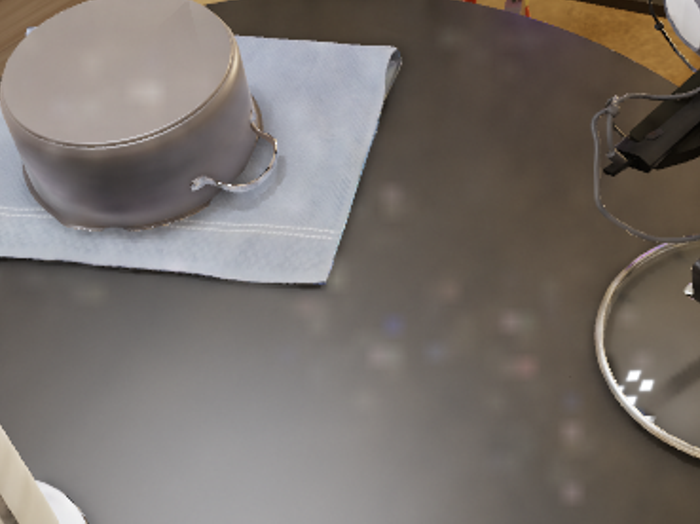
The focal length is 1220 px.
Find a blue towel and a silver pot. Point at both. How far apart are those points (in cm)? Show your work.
Blue towel: pixel (293, 209), depth ≈ 119.9 cm
Silver pot: pixel (131, 118), depth ≈ 114.4 cm
Gap across the image ≈ 16.9 cm
Depth gap = 119.9 − 114.4 = 5.5 cm
Total distance = √(gap across the image² + depth gap²) = √(16.9² + 5.5²) = 17.8 cm
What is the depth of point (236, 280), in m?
1.15
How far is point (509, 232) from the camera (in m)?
1.17
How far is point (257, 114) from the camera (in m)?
1.29
